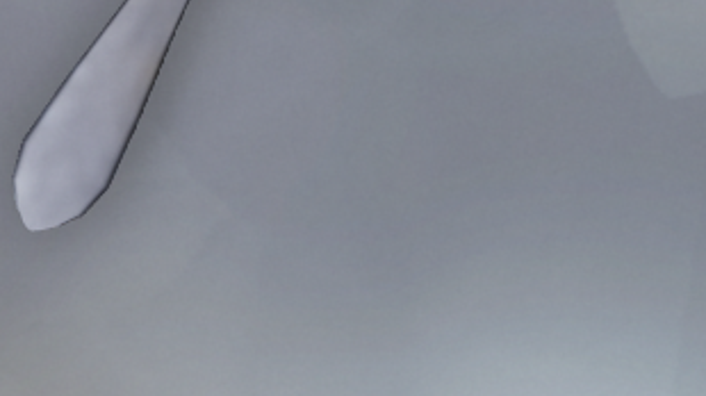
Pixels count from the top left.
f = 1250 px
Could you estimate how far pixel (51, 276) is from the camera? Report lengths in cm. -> 26.9 cm
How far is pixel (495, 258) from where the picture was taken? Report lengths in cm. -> 27.1 cm
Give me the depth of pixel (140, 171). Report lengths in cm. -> 26.5 cm
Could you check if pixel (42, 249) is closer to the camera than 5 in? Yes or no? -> no
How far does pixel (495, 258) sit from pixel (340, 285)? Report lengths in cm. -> 3.4 cm
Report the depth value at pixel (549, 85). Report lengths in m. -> 0.261 m
